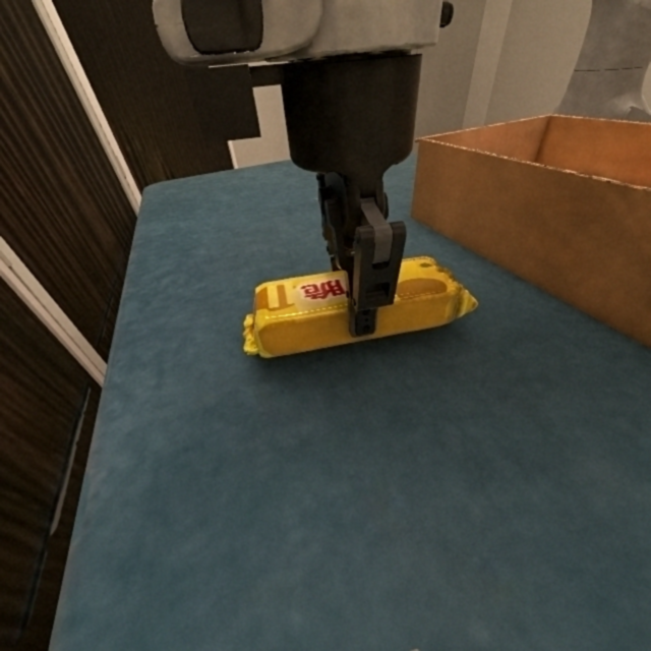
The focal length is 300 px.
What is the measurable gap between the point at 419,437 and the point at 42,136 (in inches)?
29.40

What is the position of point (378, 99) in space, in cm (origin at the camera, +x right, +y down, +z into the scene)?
(2.5, -10.6, 14.1)

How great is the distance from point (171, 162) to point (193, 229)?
0.549 metres

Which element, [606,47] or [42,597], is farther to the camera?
[606,47]

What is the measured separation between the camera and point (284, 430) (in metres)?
0.223

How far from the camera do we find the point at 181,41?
0.121 m

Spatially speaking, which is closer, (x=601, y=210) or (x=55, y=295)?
(x=601, y=210)

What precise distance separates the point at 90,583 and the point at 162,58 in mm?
1158

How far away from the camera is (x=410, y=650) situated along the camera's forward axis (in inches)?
5.36

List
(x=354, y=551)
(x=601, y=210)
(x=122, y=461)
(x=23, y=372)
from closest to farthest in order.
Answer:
(x=354, y=551) < (x=122, y=461) < (x=601, y=210) < (x=23, y=372)

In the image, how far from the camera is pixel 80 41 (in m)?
0.635

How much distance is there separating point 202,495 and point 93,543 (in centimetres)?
6.3

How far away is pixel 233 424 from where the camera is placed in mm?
230

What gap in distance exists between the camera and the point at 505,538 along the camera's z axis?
16.5 centimetres

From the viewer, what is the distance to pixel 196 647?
0.465ft

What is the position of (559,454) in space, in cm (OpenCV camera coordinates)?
(15.3, 8.4, 19.6)

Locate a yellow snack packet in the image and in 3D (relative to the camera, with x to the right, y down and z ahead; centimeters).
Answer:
(428,296), at (8.2, -2.3, 23.7)

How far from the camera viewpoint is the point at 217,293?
36.9cm
